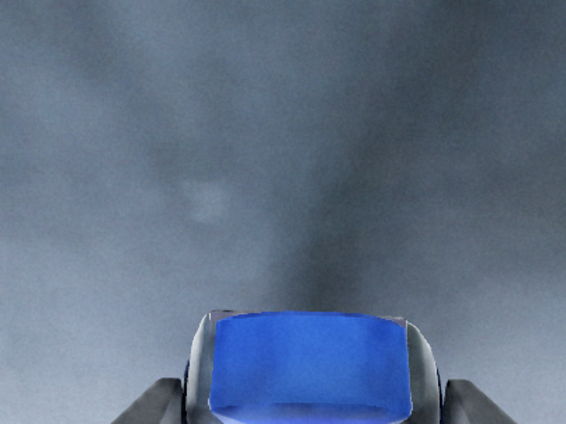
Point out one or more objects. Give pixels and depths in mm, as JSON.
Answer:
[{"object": "blue utility knife", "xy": [278, 416], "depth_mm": 98}]

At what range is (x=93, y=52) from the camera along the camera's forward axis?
0.344 ft

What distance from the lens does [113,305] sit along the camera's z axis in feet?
0.52

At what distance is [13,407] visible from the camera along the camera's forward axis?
199mm

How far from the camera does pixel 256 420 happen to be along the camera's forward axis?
99 mm

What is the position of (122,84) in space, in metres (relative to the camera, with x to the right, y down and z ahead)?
(-0.021, -0.017, 0.109)

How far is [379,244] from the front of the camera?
139 mm

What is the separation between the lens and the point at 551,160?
0.12 m

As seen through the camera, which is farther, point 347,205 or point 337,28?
point 347,205

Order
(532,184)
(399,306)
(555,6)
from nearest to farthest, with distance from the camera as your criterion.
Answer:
(555,6) < (532,184) < (399,306)

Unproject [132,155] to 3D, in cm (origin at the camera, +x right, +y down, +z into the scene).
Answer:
(-2.2, -0.8, 12.1)

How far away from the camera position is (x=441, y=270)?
0.14 m

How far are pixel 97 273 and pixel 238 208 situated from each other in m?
0.03

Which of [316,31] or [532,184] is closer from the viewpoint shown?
[316,31]

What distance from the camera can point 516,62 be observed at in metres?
0.10

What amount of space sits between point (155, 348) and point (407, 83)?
0.09 meters

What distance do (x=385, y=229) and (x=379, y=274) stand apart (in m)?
0.01

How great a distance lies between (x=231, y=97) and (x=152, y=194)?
0.03 meters
